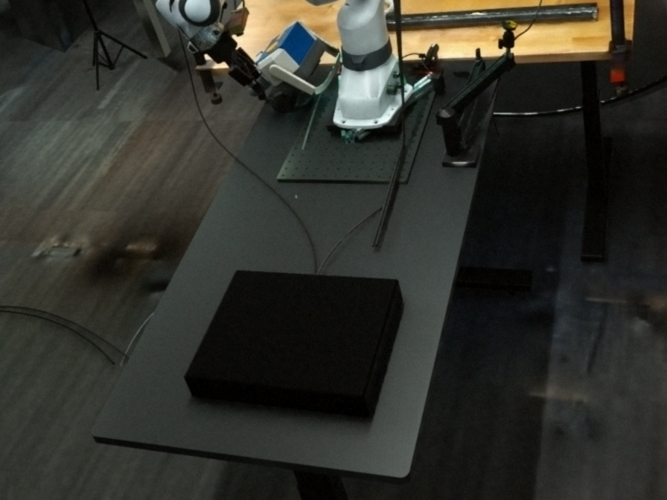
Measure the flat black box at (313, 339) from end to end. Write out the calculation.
True size ≈ 33.5 cm
Edge pixels: (207, 327), (388, 349)
Size in pixels = √((388 - 207)² + (349 - 327)²) = 182 px
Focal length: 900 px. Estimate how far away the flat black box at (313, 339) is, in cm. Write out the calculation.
Distance from the camera = focal length · true size / size in pixels = 900 · 33.5 / 182 = 165.7 cm
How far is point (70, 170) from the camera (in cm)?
377.6
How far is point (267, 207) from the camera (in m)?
2.004
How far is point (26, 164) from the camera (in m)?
3.906
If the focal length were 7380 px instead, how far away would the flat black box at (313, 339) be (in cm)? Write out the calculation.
Distance from the camera = focal length · true size / size in pixels = 7380 · 33.5 / 182 = 1358.4 cm
